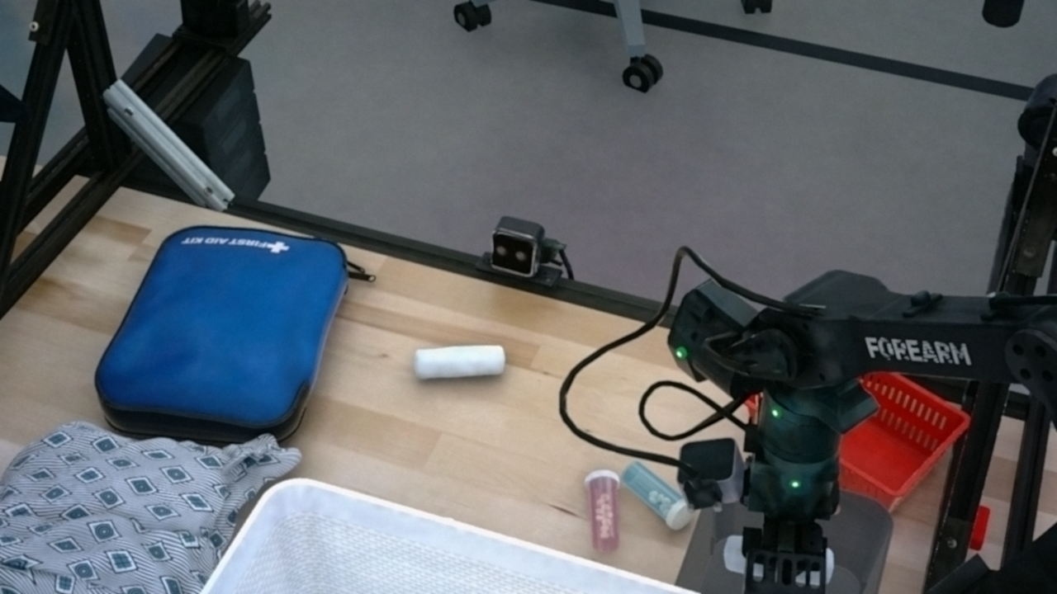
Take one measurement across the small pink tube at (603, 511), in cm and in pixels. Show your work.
Actual size: about 6.0 cm
Edge pixels: (602, 477), (605, 552)
Size in the image = sqrt((605 - 602)^2 + (552 - 477)^2) = 75 px
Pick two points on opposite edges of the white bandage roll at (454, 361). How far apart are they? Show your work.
Actual size: about 7.9 cm
Edge pixels: (413, 363), (504, 359)
Size in the image = sqrt((504 - 413)^2 + (363 - 359)^2) = 91 px
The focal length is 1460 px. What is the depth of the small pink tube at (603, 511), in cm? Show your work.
Distance = focal length * actual size / size in the image = 1460 * 6.0 / 75 = 116.8 cm
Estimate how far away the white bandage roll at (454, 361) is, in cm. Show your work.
Distance = focal length * actual size / size in the image = 1460 * 7.9 / 91 = 126.7 cm
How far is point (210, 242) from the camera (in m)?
1.335
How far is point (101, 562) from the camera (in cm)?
104.4
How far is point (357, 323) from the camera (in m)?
1.336
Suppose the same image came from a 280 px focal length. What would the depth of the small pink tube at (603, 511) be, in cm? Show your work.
Distance = focal length * actual size / size in the image = 280 * 6.0 / 75 = 22.4 cm
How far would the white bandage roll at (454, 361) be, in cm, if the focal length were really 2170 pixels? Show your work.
Distance = focal length * actual size / size in the image = 2170 * 7.9 / 91 = 188.4 cm
